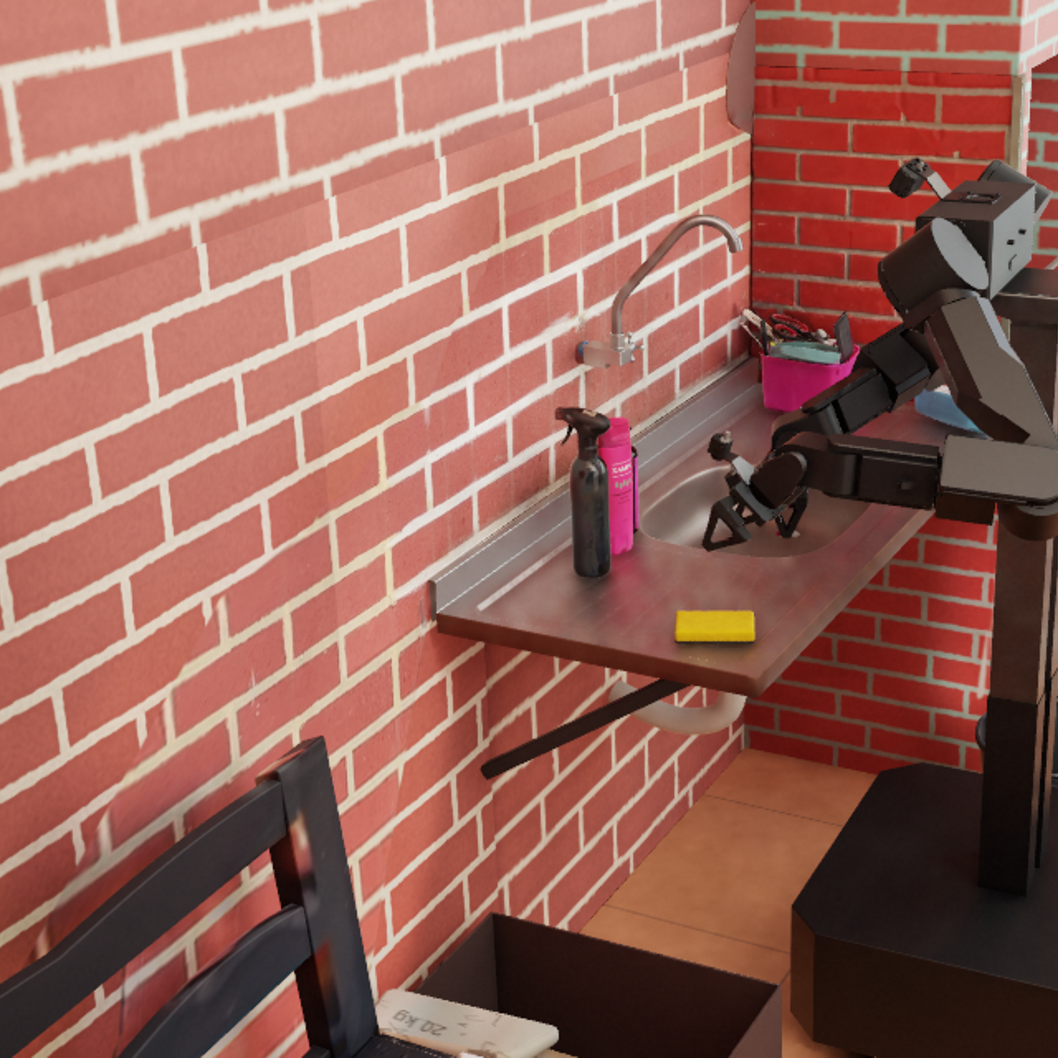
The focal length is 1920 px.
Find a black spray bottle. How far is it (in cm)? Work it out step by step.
Position in the image: (587, 495)
Opposite edges: (588, 461), (593, 578)
Span in the image = √((593 − 588)² + (578 − 461)²) = 117 px
Physical span ≈ 18.8 cm
Distance = focal length × physical span ÷ span in the image = 1920 × 18.8 ÷ 117 = 308.5 cm
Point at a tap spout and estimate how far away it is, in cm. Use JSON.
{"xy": [629, 288], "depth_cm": 305.9}
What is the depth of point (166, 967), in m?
2.404
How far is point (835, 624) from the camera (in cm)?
391.5
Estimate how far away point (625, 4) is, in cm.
311.6
